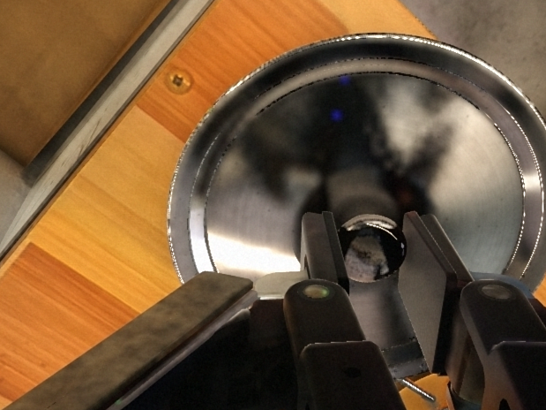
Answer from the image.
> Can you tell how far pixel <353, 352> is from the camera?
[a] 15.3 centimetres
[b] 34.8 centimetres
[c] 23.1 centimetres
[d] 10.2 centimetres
[d]
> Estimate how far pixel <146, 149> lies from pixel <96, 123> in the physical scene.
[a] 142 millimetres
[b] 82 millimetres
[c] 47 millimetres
[c]
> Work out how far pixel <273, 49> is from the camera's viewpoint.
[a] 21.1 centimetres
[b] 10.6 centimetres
[a]
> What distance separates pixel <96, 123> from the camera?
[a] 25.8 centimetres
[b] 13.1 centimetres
[a]
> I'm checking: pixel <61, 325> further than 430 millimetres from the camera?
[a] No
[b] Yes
[a]
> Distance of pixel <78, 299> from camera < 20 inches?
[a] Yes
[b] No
[a]
